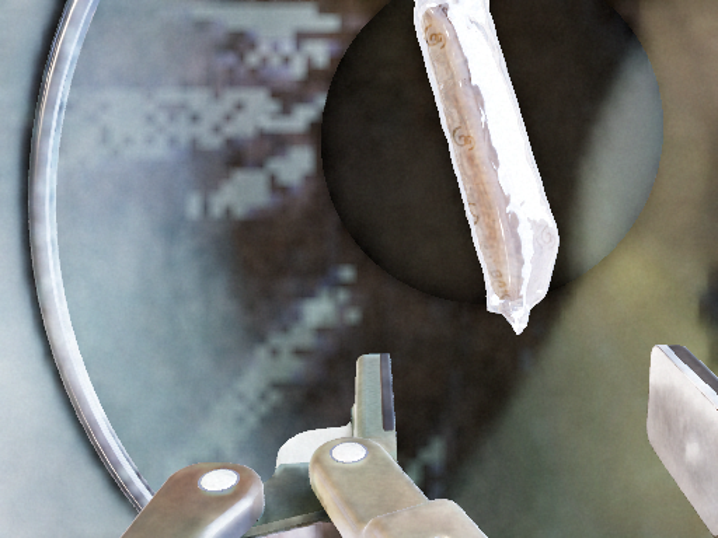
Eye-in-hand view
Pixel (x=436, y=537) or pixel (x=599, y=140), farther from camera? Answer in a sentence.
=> Of the pair pixel (x=436, y=537) and pixel (x=599, y=140), the one farther out is pixel (x=599, y=140).
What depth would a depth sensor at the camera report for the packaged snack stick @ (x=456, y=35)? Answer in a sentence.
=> The distance between the lens and the packaged snack stick @ (x=456, y=35) is 34.1 cm.
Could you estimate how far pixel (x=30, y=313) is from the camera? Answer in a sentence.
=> Pixel (x=30, y=313) appears at a camera distance of 19.6 cm.
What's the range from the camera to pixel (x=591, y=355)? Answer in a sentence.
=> From where the picture was taken, pixel (x=591, y=355) is about 34.4 cm away.
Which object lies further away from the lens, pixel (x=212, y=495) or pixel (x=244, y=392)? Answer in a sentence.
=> Comparing pixel (x=212, y=495) with pixel (x=244, y=392), the object at greater depth is pixel (x=244, y=392).
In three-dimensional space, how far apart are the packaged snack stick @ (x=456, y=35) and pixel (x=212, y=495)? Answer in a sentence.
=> The distance of the packaged snack stick @ (x=456, y=35) from pixel (x=212, y=495) is about 27.2 cm.
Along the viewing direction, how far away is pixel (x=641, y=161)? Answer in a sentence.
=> Pixel (x=641, y=161) is at a depth of 38.1 cm.
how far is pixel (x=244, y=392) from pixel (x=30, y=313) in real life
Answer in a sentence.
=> Pixel (x=30, y=313) and pixel (x=244, y=392) sit about 9.2 cm from each other.
